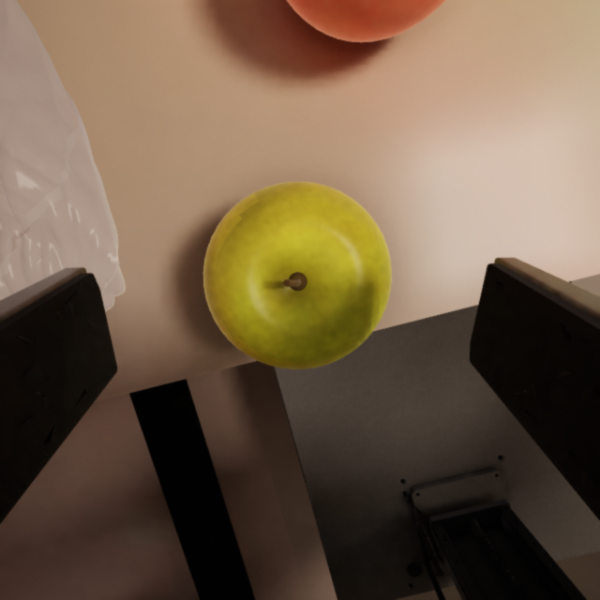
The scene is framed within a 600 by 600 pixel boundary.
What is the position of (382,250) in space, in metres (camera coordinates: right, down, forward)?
(0.026, -0.016, 0.116)

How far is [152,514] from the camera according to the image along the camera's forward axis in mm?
1033

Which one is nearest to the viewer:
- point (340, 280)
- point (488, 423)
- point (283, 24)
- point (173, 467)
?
point (340, 280)

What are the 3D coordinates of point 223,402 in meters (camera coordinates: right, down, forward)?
(-0.208, 0.279, 0.990)

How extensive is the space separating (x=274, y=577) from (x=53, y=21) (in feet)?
4.28

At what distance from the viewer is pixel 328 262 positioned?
110mm

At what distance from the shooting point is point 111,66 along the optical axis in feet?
0.50

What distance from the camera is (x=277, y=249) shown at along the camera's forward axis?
4.28 inches

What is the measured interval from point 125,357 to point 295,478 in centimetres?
98.1

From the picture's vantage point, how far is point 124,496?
1.02 meters

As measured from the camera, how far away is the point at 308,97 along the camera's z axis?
154mm

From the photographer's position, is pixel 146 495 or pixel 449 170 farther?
pixel 146 495

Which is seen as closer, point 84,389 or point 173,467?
point 84,389

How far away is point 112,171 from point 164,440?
3.262ft

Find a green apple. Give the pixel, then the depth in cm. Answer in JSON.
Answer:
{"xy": [284, 255], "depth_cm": 11.1}

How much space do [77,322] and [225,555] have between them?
4.064 feet

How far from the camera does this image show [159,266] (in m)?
0.16

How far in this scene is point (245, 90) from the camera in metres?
0.15
